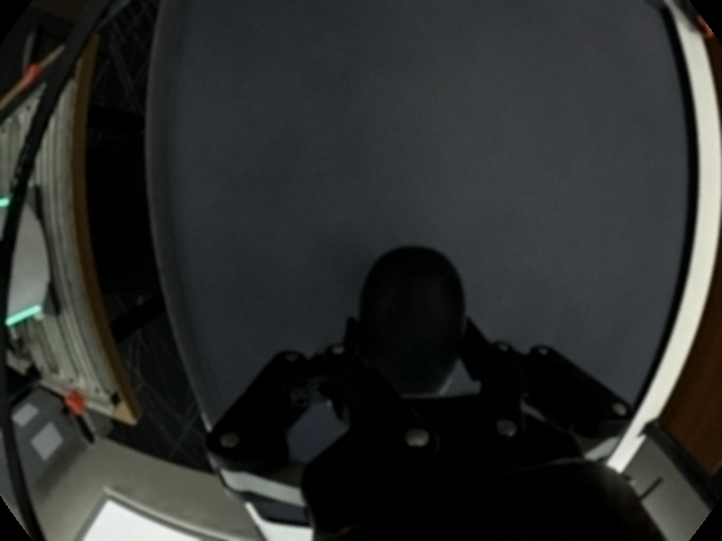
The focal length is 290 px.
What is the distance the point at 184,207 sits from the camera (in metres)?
0.211

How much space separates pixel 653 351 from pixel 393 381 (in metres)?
0.416

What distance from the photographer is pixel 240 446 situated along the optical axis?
0.206 feet

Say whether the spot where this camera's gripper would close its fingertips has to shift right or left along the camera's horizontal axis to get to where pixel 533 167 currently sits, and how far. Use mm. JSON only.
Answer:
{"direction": "right", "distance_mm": 113}

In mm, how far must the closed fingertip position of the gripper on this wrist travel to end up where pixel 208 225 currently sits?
174

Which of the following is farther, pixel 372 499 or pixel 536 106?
pixel 536 106

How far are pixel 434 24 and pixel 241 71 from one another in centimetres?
15.7

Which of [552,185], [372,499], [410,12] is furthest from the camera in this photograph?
[552,185]

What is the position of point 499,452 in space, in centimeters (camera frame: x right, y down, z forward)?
(3.6, 4.8, 6.0)

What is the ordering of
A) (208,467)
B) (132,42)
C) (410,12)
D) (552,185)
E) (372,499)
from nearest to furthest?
1. (372,499)
2. (410,12)
3. (552,185)
4. (132,42)
5. (208,467)

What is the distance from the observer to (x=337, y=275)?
22.6cm

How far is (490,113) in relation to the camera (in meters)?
0.189

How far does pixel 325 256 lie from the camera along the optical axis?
0.727 ft

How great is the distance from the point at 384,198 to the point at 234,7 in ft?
0.719

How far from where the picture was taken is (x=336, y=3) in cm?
16.5

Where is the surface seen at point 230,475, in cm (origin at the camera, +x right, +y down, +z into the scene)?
(-3.6, 5.6, 6.1)

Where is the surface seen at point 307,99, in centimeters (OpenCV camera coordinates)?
(-4.0, -12.6, 18.9)

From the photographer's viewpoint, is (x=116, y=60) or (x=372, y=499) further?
(x=116, y=60)

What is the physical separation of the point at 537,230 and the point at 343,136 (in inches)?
6.84

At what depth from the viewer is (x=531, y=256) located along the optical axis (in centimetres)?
22.0

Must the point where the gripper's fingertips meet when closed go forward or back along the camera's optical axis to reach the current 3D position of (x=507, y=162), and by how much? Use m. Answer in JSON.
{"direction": "forward", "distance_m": 0.033}

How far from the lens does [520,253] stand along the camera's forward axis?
219mm

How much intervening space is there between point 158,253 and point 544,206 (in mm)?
325

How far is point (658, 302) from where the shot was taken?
233 millimetres

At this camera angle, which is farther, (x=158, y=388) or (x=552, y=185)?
(x=158, y=388)

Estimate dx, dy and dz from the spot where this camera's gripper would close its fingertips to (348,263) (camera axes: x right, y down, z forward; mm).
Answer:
(-36, -39, 57)

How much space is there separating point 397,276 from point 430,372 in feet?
0.171
